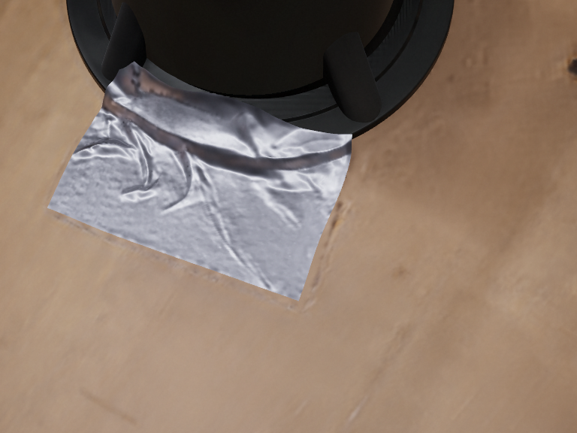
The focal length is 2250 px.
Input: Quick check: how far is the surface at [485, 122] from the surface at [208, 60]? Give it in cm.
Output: 7.7
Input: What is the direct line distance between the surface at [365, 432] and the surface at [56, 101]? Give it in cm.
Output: 12.4
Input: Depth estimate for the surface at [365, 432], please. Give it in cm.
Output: 56.1
